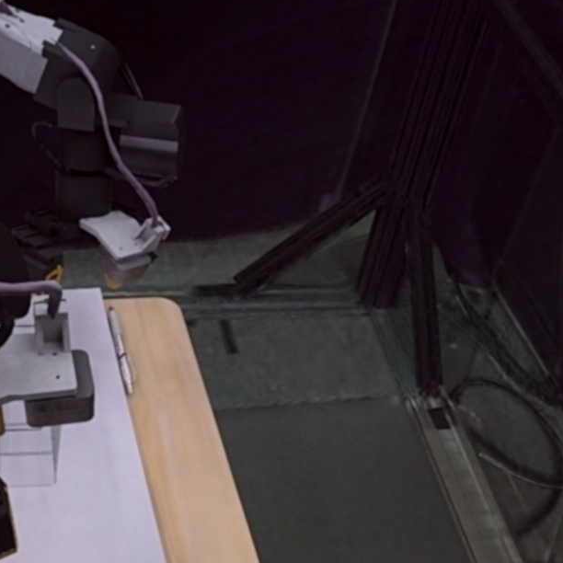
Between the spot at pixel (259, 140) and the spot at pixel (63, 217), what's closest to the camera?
the spot at pixel (63, 217)
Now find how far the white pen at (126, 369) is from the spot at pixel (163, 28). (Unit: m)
approx. 1.05 m
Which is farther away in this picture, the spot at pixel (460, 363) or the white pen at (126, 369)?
the spot at pixel (460, 363)
